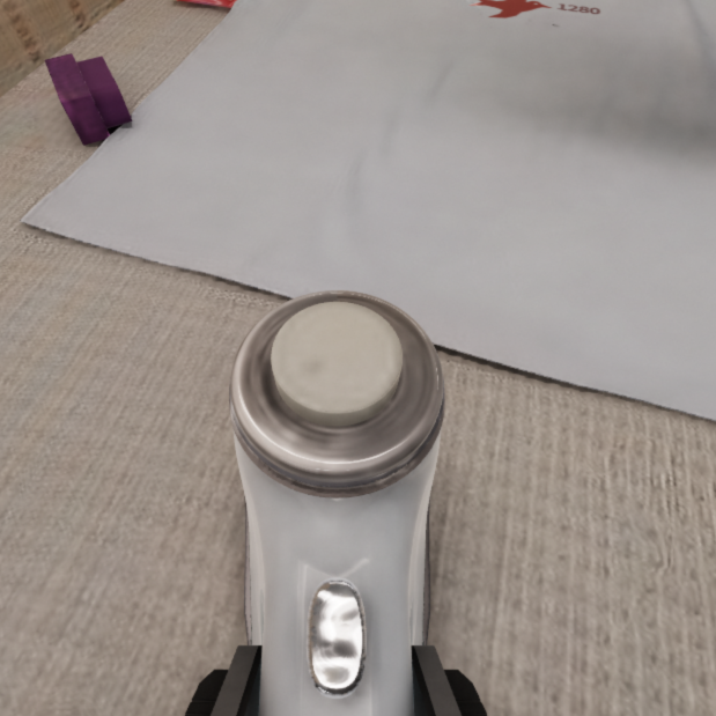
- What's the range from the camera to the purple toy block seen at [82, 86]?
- around 0.295 m
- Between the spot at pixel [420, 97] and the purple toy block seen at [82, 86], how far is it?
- around 0.237 m
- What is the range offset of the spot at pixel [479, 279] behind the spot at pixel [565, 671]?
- around 0.089 m
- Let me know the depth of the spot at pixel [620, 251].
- around 0.267 m
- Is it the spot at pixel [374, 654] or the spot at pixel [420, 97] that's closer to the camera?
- the spot at pixel [374, 654]
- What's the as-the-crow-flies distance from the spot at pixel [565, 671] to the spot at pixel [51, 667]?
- around 0.183 m
